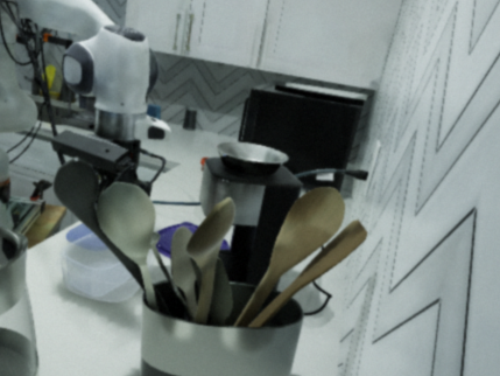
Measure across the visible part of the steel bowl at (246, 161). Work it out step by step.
True span ≈ 11.2 cm
Edges: (219, 154), (282, 164)
Span in pixels = √((282 − 219)² + (164 − 154)²) = 64 px
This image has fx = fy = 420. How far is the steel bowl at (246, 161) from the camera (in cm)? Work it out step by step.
Distance from the camera = focal length × true span ÷ span in pixels = 420 × 11.2 ÷ 64 = 73.5 cm
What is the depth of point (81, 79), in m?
0.689
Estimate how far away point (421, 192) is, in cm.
39.6
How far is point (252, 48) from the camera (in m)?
1.704
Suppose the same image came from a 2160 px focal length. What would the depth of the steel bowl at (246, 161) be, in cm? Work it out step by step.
Distance from the camera = focal length × true span ÷ span in pixels = 2160 × 11.2 ÷ 64 = 378.0 cm
